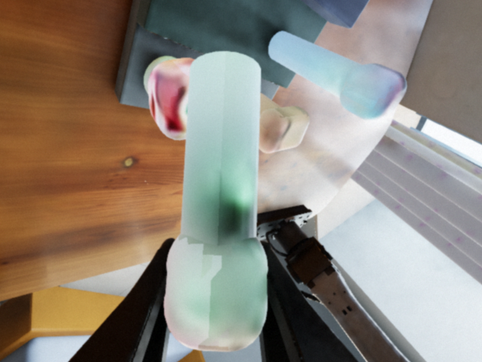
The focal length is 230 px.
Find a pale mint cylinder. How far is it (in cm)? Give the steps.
Pixel: (217, 227)
Edge pixels: (215, 52), (215, 351)
Size in the image = 351 − 52 = 299 px
True size ≈ 9.5 cm
Distance = focal length × true size / size in the image = 230 × 9.5 / 299 = 7.3 cm
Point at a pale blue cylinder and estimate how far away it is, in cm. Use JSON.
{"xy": [378, 97], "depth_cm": 13.3}
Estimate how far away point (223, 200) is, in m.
0.076
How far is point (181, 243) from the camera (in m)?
0.078
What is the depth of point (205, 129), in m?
0.079
